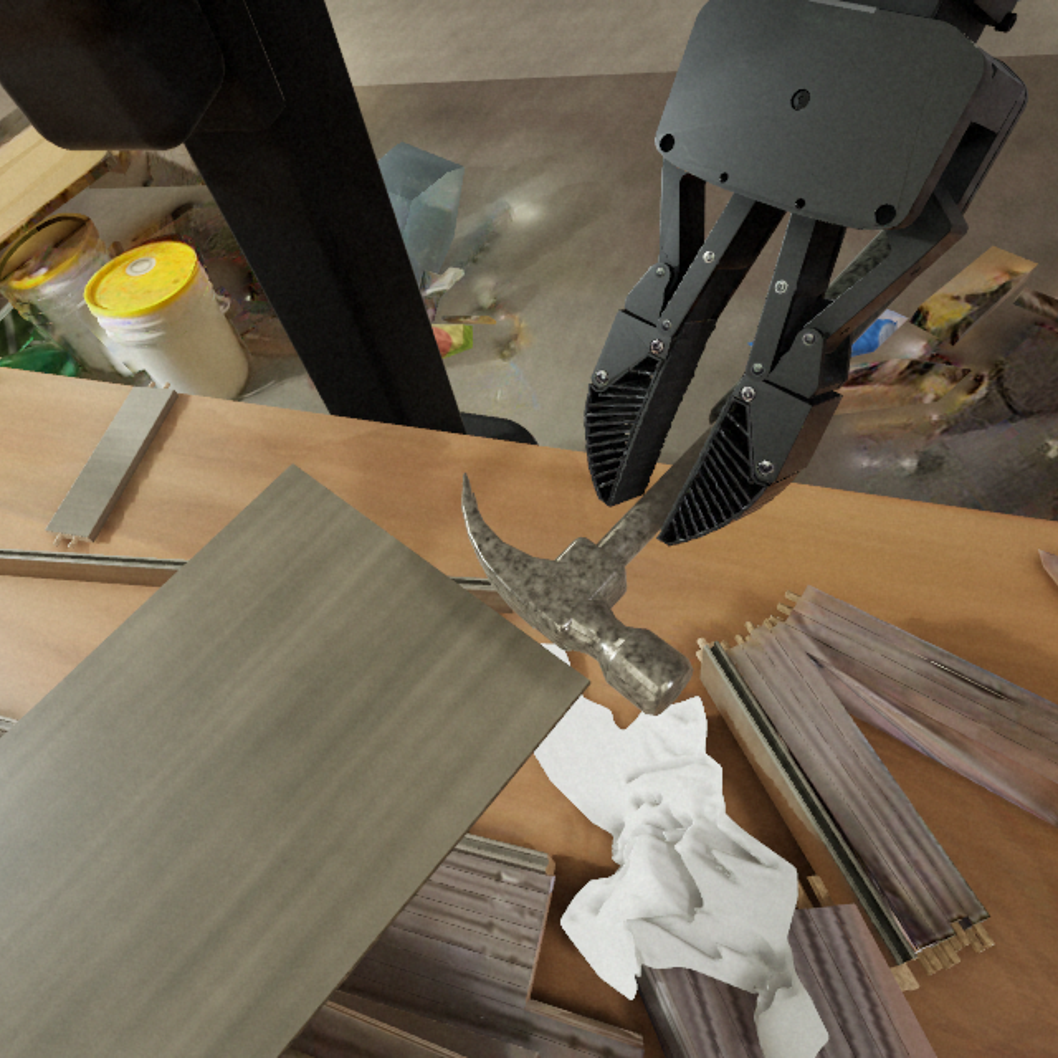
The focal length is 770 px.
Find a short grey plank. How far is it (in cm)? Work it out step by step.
Pixel: (111, 481)
Edges: (67, 538), (160, 388)
Span in the image = sqrt((160 - 67)^2 + (538 - 388)^2) = 176 px
Physical span ≈ 20.9 cm
Distance = focal length * physical span / span in the image = 770 * 20.9 / 176 = 91.4 cm
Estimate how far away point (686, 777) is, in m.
0.512
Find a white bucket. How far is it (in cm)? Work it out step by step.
Pixel: (177, 329)
Edges: (127, 350), (219, 306)
Span in the image = sqrt((219 - 127)^2 + (350 - 306)^2) = 102 px
Physical span ≈ 27.4 cm
Distance = focal length * physical span / span in the image = 770 * 27.4 / 102 = 206.8 cm
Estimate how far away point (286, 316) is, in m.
1.077
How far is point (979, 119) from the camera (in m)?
0.196
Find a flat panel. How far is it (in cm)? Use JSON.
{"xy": [195, 746], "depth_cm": 37.6}
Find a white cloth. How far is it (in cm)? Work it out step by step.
Pixel: (685, 835)
Edges: (572, 901), (784, 860)
Span in the image = sqrt((784 - 572)^2 + (901 - 860)^2) = 216 px
Physical span ≈ 13.6 cm
Distance = focal length * physical span / span in the image = 770 * 13.6 / 216 = 48.5 cm
